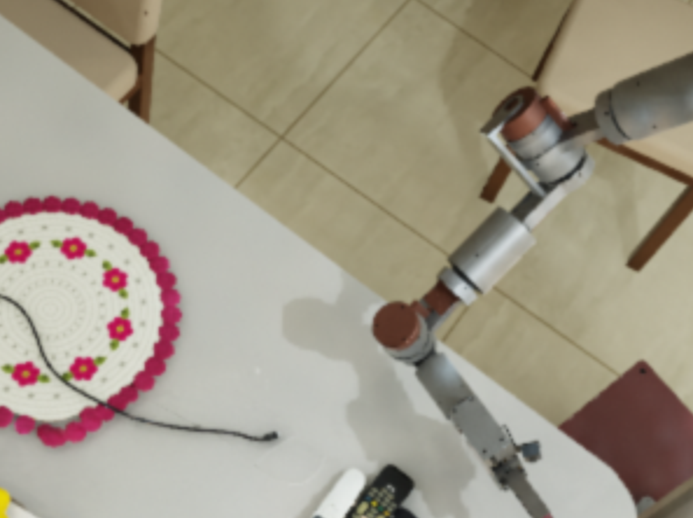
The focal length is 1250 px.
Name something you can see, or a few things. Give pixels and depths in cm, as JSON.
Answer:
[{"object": "large black remote", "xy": [390, 488], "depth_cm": 177.5}, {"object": "crocheted table mat", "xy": [45, 267], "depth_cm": 184.8}]

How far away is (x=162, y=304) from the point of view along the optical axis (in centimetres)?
185.5

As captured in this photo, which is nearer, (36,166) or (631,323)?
(36,166)

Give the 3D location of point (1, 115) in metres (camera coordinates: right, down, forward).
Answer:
(-0.542, -0.225, 1.956)

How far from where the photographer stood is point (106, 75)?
2372mm

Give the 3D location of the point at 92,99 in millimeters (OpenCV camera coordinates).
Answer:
(-408, -256, 1999)

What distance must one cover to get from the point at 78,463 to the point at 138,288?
0.914ft

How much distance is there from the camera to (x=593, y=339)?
112.15 inches

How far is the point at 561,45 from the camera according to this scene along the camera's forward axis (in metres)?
2.605

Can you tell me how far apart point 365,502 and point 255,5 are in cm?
167.9

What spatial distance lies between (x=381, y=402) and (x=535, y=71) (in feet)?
4.916

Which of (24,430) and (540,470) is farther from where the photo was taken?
(540,470)

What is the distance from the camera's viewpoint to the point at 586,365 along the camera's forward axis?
281.6 centimetres

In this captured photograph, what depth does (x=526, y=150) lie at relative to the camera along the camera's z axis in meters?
1.688

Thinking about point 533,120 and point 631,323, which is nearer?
point 533,120

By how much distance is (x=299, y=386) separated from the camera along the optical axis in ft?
6.043

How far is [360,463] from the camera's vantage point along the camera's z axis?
71.08 inches

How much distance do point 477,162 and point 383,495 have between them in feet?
4.561
